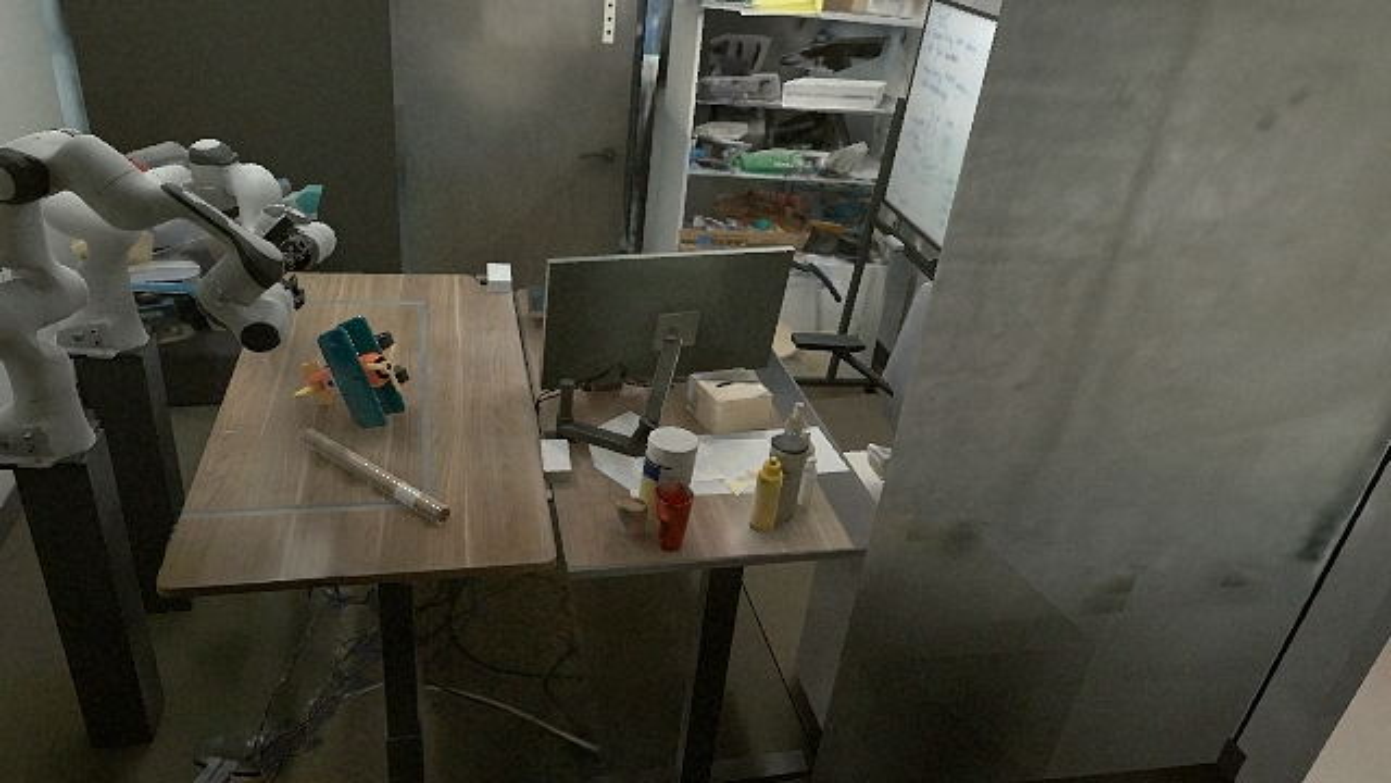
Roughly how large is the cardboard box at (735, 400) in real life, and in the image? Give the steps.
Physical size ≈ 23.4 cm
Opposite edges: (687, 406), (771, 396)
Size in pixels = sqrt((771 - 687)^2 + (406 - 396)^2) = 85 px
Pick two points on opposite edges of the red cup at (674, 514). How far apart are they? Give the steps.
Physical size ≈ 15.1 cm
Opposite edges: (674, 481), (674, 551)
Size in pixels = 551 - 481 = 70 px
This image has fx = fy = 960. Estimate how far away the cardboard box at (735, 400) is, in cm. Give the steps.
Distance from the camera = focal length * physical size / size in pixels = 960 * 23.4 / 85 = 264.3 cm
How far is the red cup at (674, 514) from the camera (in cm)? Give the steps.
Distance from the camera = focal length * physical size / size in pixels = 960 * 15.1 / 70 = 207.1 cm
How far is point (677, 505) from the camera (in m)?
2.02
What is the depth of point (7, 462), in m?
2.02
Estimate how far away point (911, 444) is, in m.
1.99
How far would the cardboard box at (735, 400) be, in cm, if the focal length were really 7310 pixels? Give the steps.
Distance from the camera = focal length * physical size / size in pixels = 7310 * 23.4 / 85 = 2012.4 cm
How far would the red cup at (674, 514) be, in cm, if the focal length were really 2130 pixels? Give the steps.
Distance from the camera = focal length * physical size / size in pixels = 2130 * 15.1 / 70 = 459.5 cm
